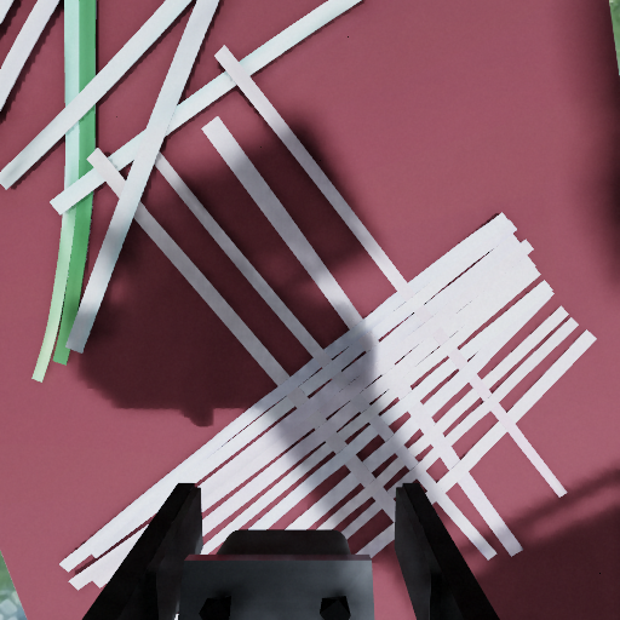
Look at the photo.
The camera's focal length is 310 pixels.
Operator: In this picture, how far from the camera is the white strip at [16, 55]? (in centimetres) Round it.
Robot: About 17 cm
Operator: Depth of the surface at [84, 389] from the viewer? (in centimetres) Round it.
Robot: About 19 cm
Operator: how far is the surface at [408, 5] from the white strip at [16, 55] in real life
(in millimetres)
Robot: About 216 mm
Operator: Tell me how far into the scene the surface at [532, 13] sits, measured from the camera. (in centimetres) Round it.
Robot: About 17 cm
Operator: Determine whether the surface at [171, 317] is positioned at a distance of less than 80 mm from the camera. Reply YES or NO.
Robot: NO
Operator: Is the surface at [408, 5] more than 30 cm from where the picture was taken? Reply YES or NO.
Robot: NO
